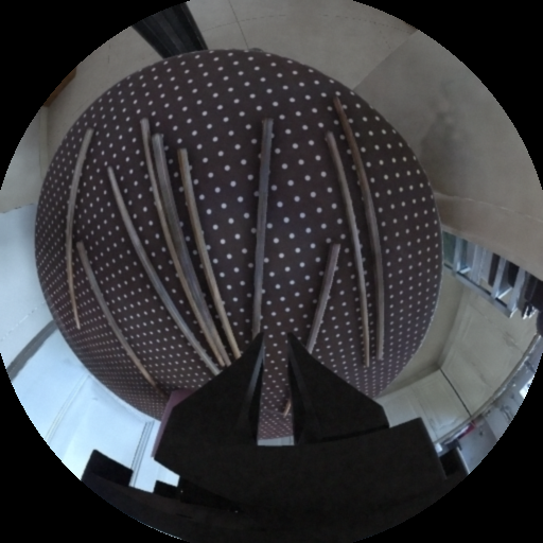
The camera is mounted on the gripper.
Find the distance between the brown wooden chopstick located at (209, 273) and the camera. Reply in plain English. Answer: Approximately 5.6in.
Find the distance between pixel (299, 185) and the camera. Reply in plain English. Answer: Approximately 4.8in.
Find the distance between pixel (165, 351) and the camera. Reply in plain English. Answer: Approximately 7.3in.
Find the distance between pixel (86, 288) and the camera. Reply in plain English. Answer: Approximately 6.0in.
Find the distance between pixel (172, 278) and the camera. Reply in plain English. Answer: Approximately 5.9in.
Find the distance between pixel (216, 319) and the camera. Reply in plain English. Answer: Approximately 6.5in.
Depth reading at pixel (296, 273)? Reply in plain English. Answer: Maybe 5.9in.
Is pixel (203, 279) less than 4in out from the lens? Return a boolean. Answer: false
